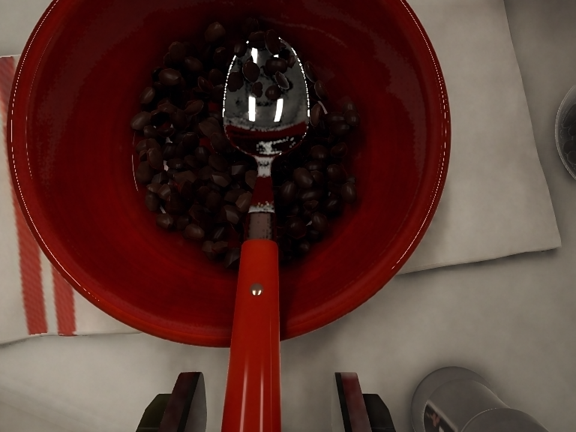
What's the range from the camera to the dark beans near (x=286, y=196)? I need it in centimetres.
Answer: 17.6
What's the distance between the red handled spoon near (x=256, y=375) and the dark beans near (x=286, y=196)? I need it in centimetres.
Answer: 8.4
What is the distance between the camera and the red handled spoon near (x=256, y=375)? I need it in centimetres.
Answer: 11.5
Can you see whether point (x=369, y=355) or point (x=413, y=239) is farther from the camera?
Answer: point (x=369, y=355)
In terms of depth, which comes first from the camera: point (x=233, y=403) or point (x=249, y=184)?
Answer: point (x=233, y=403)
Measure the straight-line distance from point (x=501, y=245) to point (x=233, y=403). I need it in centimetres.
Answer: 15.0
